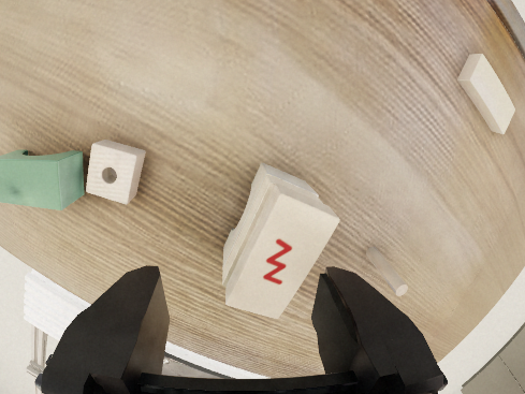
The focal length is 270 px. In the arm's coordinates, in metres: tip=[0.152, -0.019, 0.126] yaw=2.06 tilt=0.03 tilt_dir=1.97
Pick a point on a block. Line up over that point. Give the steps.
Block: pixel (300, 229)
Going straight down, the gripper lands at: (237, 204)
Offset right in the image ≈ 0.024 m
Offset up in the image ≈ 0.012 m, after correcting for the viewing angle (in raw pixels, the point is below the landing spot)
Image right, in the arm's axes = (cos(yaw), sin(yaw)) = (cos(2.06), sin(2.06)) = (-0.470, 0.883)
Image up, in the arm's axes = (-sin(yaw), cos(yaw)) = (-0.883, -0.470)
Move = offset right × image right + offset up × image up = 0.024 × (-0.470, 0.883) + 0.012 × (-0.883, -0.470) = (-0.022, 0.016) m
New position = tip + move = (0.152, -0.019) + (-0.022, 0.016) = (0.130, -0.003) m
Length of the move = √((-0.022)² + 0.016²) = 0.027 m
Lined up before moving (within 0.02 m)? 0.027 ≥ 0.02, so no
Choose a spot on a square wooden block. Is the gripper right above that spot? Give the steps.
Square wooden block: pixel (119, 180)
Going straight down, the gripper lands at: (237, 204)
Offset right in the image ≈ -0.067 m
Offset up in the image ≈ 0.022 m
Image right, in the arm's axes = (cos(yaw), sin(yaw)) = (cos(2.06), sin(2.06)) = (-0.470, 0.883)
Image up, in the arm's axes = (-sin(yaw), cos(yaw)) = (-0.883, -0.470)
Move = offset right × image right + offset up × image up = -0.067 × (-0.470, 0.883) + 0.022 × (-0.883, -0.470) = (0.012, -0.070) m
New position = tip + move = (0.152, -0.019) + (0.012, -0.070) = (0.164, -0.089) m
Length of the move = √(0.012² + (-0.070)²) = 0.071 m
Lined up (within 0.02 m)? 0.071 ≥ 0.02, so no
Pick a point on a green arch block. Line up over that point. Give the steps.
Green arch block: pixel (28, 189)
Going straight down, the gripper lands at: (237, 204)
Offset right in the image ≈ -0.128 m
Offset up in the image ≈ 0.026 m
Image right, in the arm's axes = (cos(yaw), sin(yaw)) = (cos(2.06), sin(2.06)) = (-0.470, 0.883)
Image up, in the arm's axes = (-sin(yaw), cos(yaw)) = (-0.883, -0.470)
Move = offset right × image right + offset up × image up = -0.128 × (-0.470, 0.883) + 0.026 × (-0.883, -0.470) = (0.037, -0.125) m
New position = tip + move = (0.152, -0.019) + (0.037, -0.125) = (0.189, -0.144) m
Length of the move = √(0.037² + (-0.125)²) = 0.130 m
Lined up before moving (within 0.02 m)? 0.130 ≥ 0.02, so no
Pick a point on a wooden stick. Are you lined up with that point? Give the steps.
Wooden stick: pixel (397, 281)
Going straight down, the gripper lands at: (237, 204)
Offset right in the image ≈ 0.097 m
Offset up in the image ≈ -0.033 m
Image right, in the arm's axes = (cos(yaw), sin(yaw)) = (cos(2.06), sin(2.06)) = (-0.470, 0.883)
Image up, in the arm's axes = (-sin(yaw), cos(yaw)) = (-0.883, -0.470)
Move = offset right × image right + offset up × image up = 0.097 × (-0.470, 0.883) + (-0.033) × (-0.883, -0.470) = (-0.016, 0.101) m
New position = tip + move = (0.152, -0.019) + (-0.016, 0.101) = (0.136, 0.082) m
Length of the move = √((-0.016)² + 0.101²) = 0.102 m
Lined up (within 0.02 m)? 0.102 ≥ 0.02, so no
